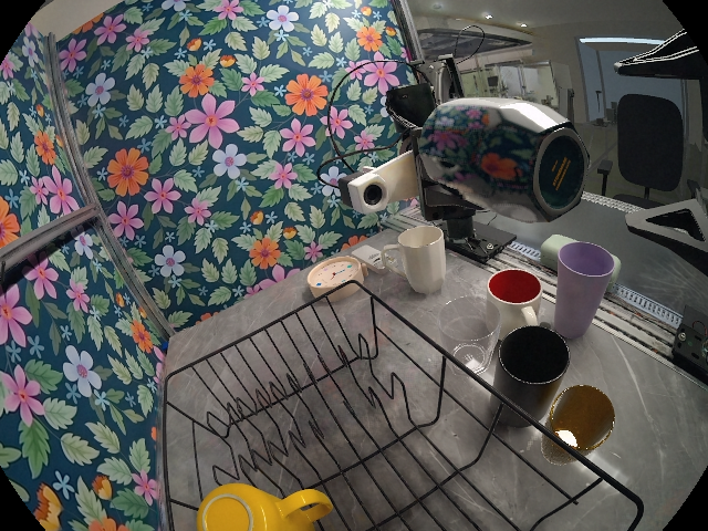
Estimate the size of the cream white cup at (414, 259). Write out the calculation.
Real size ~ 11.8 cm
Edges: (381, 259), (445, 259)
Size in pixels = 445 - 381 = 64 px
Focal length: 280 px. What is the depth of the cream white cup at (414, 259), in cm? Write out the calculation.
Distance = focal length * real size / size in pixels = 280 * 11.8 / 64 = 51.6 cm
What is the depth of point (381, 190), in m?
0.26
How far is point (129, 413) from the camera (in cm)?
34.3
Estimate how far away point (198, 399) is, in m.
0.42
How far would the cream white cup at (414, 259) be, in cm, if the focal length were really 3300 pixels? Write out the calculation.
Distance = focal length * real size / size in pixels = 3300 * 11.8 / 64 = 608.4 cm
